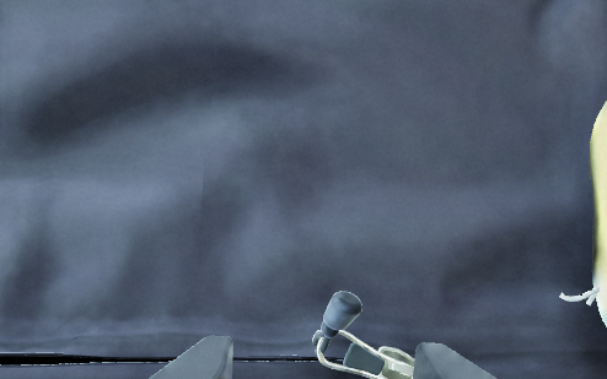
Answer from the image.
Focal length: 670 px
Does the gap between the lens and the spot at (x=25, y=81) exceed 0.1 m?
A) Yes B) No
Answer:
A
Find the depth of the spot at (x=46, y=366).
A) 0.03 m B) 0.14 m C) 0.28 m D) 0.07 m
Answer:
B
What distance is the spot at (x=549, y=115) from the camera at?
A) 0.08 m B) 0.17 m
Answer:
B
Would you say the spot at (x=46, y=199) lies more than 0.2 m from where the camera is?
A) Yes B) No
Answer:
B
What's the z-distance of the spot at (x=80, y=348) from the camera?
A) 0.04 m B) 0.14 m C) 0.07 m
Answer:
B
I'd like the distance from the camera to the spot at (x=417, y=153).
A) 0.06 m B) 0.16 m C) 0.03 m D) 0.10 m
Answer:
B
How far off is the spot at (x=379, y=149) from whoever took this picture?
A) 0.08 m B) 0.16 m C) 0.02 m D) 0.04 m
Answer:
B
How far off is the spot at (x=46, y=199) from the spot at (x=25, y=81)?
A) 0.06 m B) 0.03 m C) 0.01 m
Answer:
B
